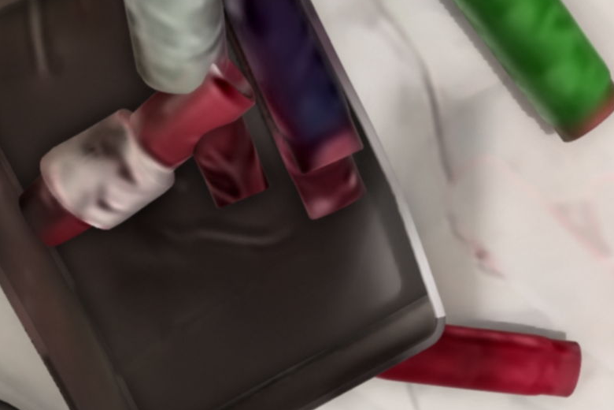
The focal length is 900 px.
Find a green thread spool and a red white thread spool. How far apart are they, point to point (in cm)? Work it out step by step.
Green thread spool: at (548, 27), depth ~ 18.2 cm
Red white thread spool: at (119, 176), depth ~ 17.9 cm
Difference across the image ~ 9.1 cm
Depth difference = 18.2 - 17.9 = 0.3 cm
Total distance = sqrt(difference across the image**2 + depth difference**2) = sqrt(9.1**2 + 0.3**2) = 9.1 cm
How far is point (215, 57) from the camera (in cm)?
16.8
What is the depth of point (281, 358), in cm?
19.6
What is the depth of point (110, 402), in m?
0.19
